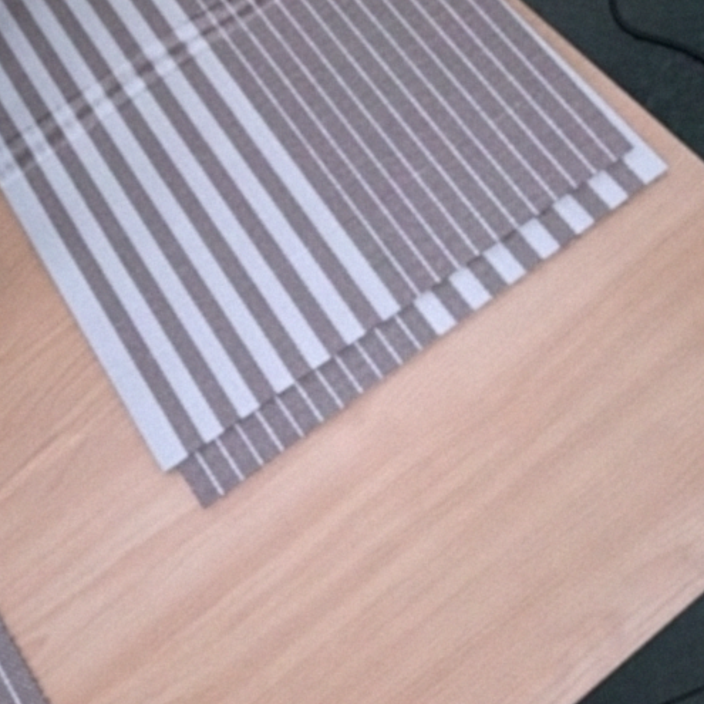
Compute the norm of the vector from the striped placemat located at x=265, y=444 to the point at x=51, y=630. [meters] Roughly is fine. 0.14m.
The point at x=673, y=467 — depth (meters)? Roughly is fine. 0.31m.
Tell me by how much the point at x=667, y=662 is farther from the camera than the point at x=433, y=306. [meters] Roughly is fine. 0.45m.
The point at x=107, y=47 or the striped placemat located at x=265, y=444: which one is nearer the camera? The striped placemat located at x=265, y=444.
Camera-to-point at x=51, y=630 range (meters)? Roughly is fine. 0.35m.
